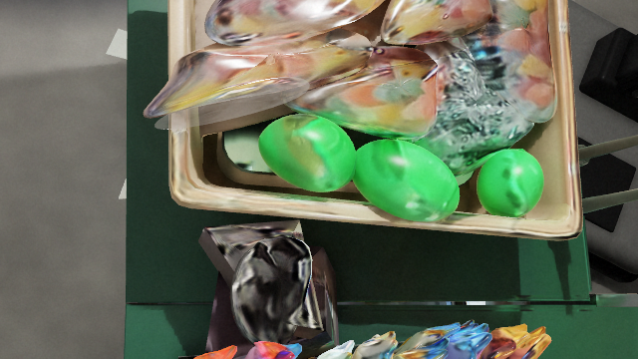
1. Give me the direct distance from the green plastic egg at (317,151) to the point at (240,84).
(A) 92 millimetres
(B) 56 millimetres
B
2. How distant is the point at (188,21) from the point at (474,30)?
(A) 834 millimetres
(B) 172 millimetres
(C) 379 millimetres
B
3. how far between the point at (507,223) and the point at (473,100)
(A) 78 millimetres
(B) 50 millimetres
A
